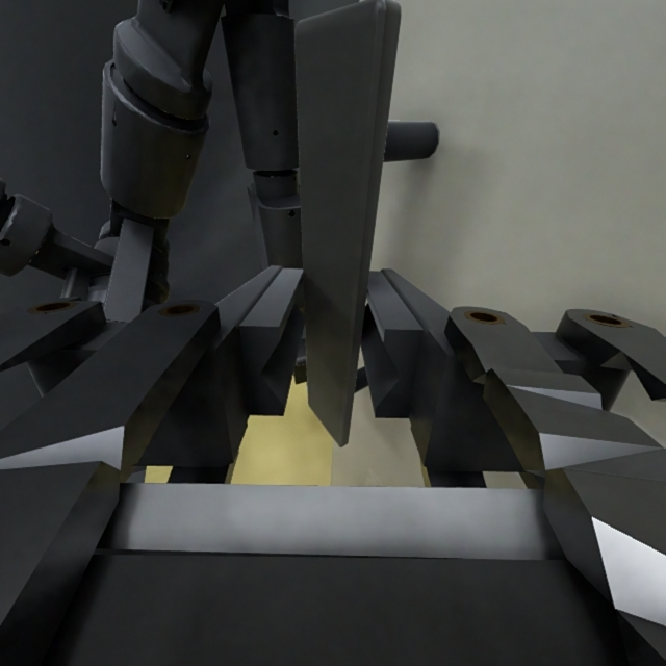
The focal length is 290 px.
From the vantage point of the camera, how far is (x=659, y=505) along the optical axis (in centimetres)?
1.7

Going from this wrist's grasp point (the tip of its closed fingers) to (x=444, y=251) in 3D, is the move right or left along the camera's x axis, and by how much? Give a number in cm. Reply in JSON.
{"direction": "right", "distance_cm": 3.6}

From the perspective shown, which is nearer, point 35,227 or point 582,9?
point 582,9

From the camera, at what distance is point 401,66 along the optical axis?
8.2 centimetres

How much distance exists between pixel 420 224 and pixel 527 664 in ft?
0.320

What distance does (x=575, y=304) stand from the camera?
0.217 feet

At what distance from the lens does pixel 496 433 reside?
0.161 feet

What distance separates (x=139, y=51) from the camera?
0.570 feet

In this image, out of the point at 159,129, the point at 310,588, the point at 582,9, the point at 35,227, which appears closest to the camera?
the point at 310,588

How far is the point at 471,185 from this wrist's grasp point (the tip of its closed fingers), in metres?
0.055

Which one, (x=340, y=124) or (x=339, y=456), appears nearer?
(x=340, y=124)

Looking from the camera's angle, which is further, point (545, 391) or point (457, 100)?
point (457, 100)

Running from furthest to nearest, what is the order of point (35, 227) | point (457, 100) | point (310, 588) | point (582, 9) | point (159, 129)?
point (35, 227) > point (159, 129) > point (457, 100) > point (582, 9) > point (310, 588)

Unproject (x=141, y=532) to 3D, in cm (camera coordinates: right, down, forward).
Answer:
(-1.3, 1.4, 2.0)

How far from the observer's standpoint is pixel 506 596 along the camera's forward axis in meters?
0.017

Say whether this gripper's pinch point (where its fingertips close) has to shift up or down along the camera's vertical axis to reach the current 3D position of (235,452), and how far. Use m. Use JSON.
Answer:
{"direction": "down", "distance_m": 0.035}

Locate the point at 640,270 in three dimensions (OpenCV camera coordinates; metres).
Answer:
(0.060, -0.012, 0.056)

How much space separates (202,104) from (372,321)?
0.701 ft

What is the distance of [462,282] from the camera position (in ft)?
0.291

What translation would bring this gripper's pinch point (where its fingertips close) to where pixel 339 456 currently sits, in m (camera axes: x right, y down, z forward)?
(0.006, 0.115, 0.132)

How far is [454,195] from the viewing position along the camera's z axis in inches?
3.21

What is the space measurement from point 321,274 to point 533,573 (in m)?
0.082

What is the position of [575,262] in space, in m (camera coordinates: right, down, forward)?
(0.054, -0.016, 0.064)

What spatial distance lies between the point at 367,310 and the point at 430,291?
2.3cm

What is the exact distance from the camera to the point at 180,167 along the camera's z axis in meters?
0.227
